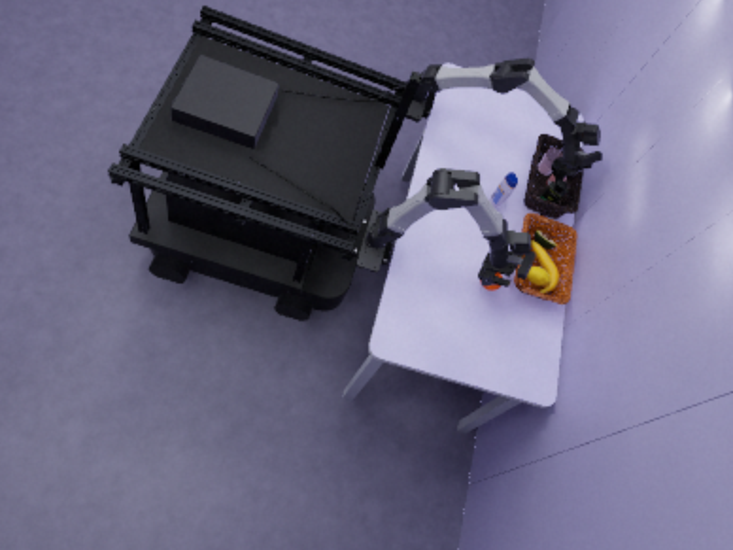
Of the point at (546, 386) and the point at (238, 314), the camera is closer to the point at (546, 386).
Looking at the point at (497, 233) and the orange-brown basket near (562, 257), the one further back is the orange-brown basket near (562, 257).
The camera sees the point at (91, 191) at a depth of 2.74 m.
